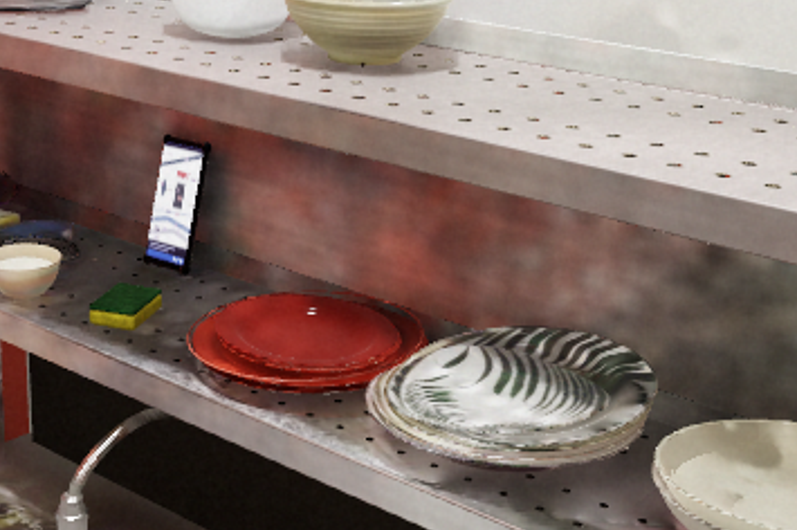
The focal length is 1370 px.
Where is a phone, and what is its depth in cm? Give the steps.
Position in the image: (176, 165)
Edge pixels: (166, 268), (188, 139)
Span in pixels = √((188 − 166)² + (268 − 139)²) = 131 px
True span ≈ 15.9 cm
Distance = focal length × true span ÷ span in pixels = 1370 × 15.9 ÷ 131 = 166.3 cm
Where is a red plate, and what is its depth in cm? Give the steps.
Position in the image: (315, 317)
Edge pixels: (216, 330), (396, 330)
Span in pixels = 396 − 216 = 180 px
True span ≈ 18.9 cm
Distance = focal length × true span ÷ span in pixels = 1370 × 18.9 ÷ 180 = 143.8 cm
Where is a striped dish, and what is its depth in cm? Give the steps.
Position in the image: (495, 385)
Edge pixels: (386, 389), (603, 389)
Span in pixels = 603 − 386 = 217 px
True span ≈ 19.7 cm
Distance = focal length × true span ÷ span in pixels = 1370 × 19.7 ÷ 217 = 124.4 cm
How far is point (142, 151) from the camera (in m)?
1.730
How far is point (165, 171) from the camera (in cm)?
167.7
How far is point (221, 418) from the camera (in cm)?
134.9
